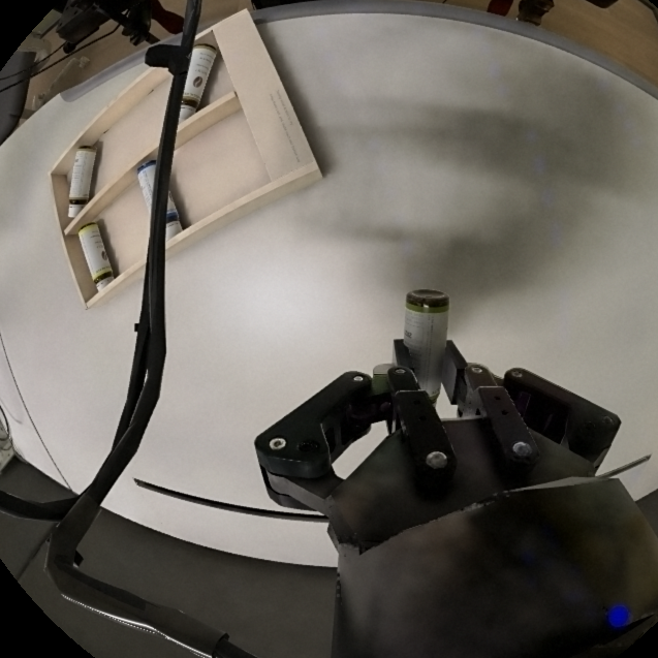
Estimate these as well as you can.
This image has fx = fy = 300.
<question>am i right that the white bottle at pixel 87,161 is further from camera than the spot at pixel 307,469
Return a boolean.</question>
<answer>true</answer>
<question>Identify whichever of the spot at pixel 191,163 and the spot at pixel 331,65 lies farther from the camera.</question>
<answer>spot at pixel 191,163</answer>
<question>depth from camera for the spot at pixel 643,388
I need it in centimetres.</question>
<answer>23.8</answer>
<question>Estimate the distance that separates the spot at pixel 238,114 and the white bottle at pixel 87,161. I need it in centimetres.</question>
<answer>18.0</answer>
